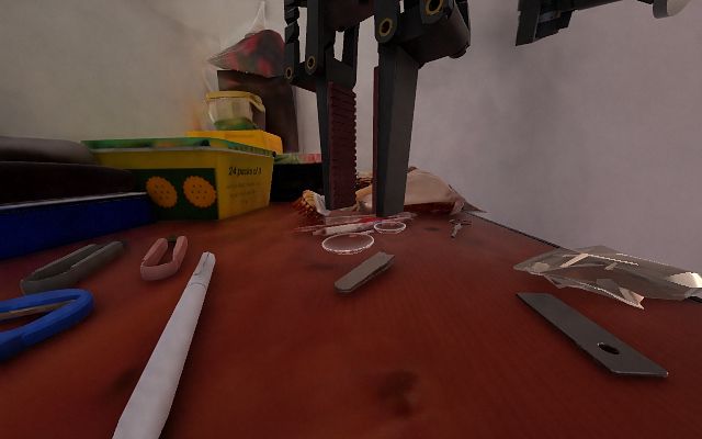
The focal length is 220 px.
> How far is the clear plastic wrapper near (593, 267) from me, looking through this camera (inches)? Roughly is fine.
Depth: 5 inches.
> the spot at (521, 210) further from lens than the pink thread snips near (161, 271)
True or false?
true
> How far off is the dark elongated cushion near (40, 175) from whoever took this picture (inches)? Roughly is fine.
That's 8 inches.
